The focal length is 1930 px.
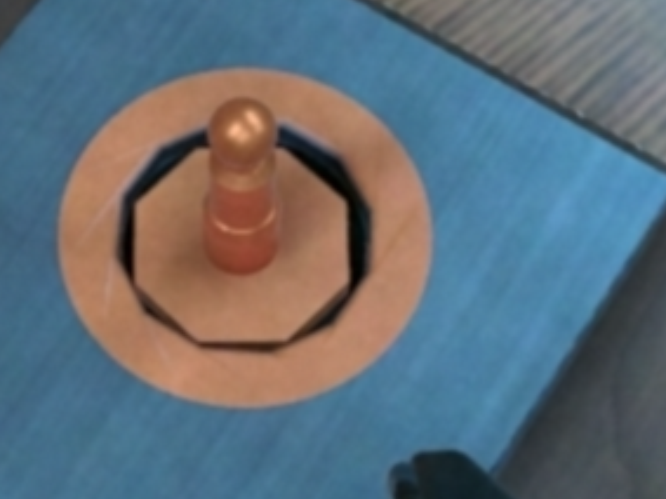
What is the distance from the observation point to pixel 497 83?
0.634 ft

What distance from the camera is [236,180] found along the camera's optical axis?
0.17 m

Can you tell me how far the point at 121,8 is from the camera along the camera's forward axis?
195 mm

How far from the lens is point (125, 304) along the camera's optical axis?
0.595 ft

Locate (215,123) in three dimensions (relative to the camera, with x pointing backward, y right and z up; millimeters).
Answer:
(-163, -10, 11)

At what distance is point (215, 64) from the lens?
193 millimetres

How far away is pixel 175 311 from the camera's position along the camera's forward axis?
182 millimetres

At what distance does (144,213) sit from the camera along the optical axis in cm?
18.6

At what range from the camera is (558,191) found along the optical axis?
18.9cm

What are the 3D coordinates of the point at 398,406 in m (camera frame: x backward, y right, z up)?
(-0.179, 0.006, -0.014)
